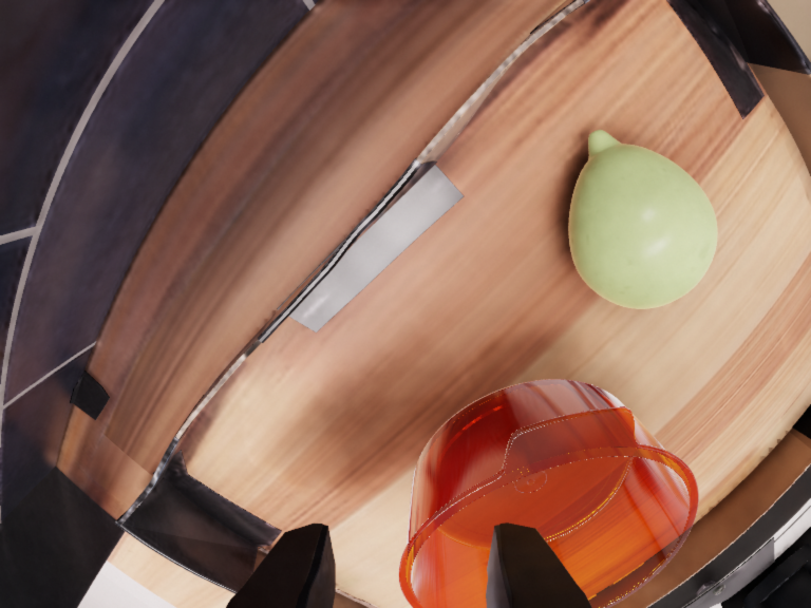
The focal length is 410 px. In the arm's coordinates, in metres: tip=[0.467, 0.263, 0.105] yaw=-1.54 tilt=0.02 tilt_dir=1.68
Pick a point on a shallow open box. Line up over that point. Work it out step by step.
Shallow open box: pixel (185, 540)
Where the gripper would land: (409, 514)
Error right in the image ≈ -0.086 m
Error up in the image ≈ -0.031 m
Image right, in the arm's axes = (cos(yaw), sin(yaw)) = (cos(-1.54), sin(-1.54)) = (0.031, -1.000)
Image up, in the arm's axes = (-sin(yaw), cos(yaw)) = (1.000, 0.031)
Move = error right * image right + error up * image up = -0.086 * (0.031, -1.000) + (-0.031) * (1.000, 0.031) = (-0.034, 0.085) m
Goal = tip + move = (0.467, 0.263) + (-0.034, 0.085) = (0.433, 0.348) m
Distance to move = sqrt((-0.034)^2 + 0.085^2) = 0.092 m
Lined up before the move (within 0.02 m)? 0.092 >= 0.02, so no
